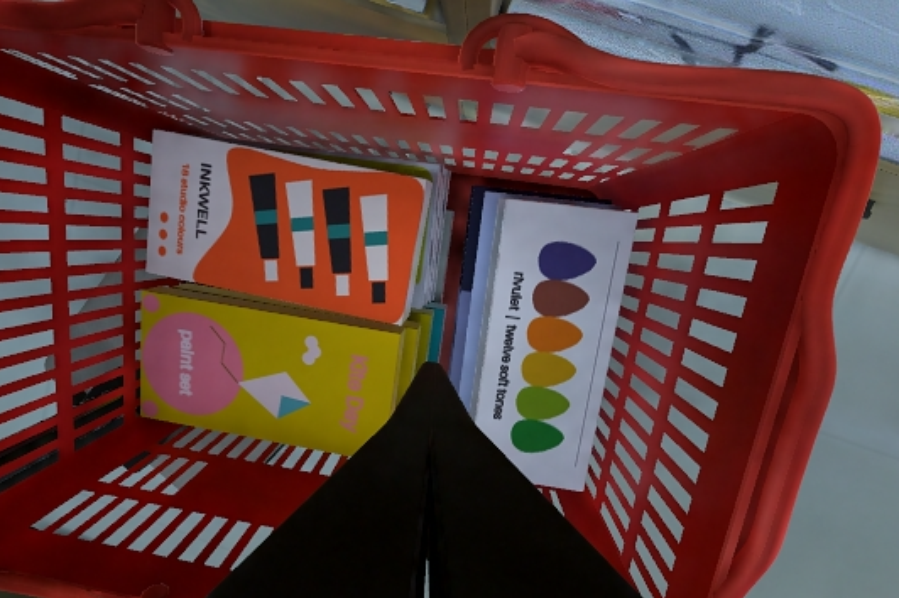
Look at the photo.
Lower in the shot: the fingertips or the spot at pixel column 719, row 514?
The spot at pixel column 719, row 514 is lower in the shot.
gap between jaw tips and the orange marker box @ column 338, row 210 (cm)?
I'd put it at 25 cm.
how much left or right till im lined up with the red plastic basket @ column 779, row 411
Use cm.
Roughly 15 cm to the right.
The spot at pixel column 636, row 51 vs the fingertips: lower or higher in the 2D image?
The spot at pixel column 636, row 51 is higher in the 2D image.
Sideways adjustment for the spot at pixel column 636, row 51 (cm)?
Roughly 19 cm to the right.
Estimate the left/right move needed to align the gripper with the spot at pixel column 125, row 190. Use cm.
That's 23 cm to the left.
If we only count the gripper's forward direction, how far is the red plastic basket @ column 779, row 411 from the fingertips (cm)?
About 6 cm.
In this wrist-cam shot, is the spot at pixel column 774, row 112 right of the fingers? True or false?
True.
